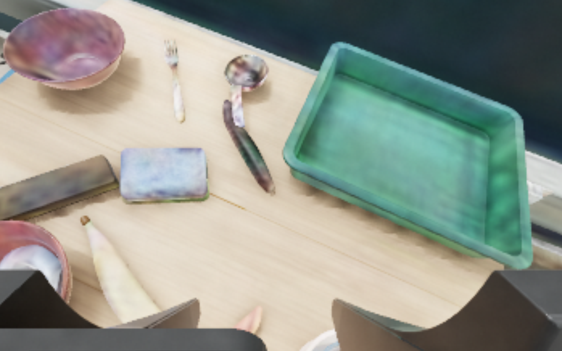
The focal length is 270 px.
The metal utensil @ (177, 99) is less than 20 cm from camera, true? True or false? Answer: false
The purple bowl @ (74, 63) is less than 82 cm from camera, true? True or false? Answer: true
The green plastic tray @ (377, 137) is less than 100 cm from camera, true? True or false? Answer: true
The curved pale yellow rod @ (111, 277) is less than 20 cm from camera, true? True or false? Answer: false
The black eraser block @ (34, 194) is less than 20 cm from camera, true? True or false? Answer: false
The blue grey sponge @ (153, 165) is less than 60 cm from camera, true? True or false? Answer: true
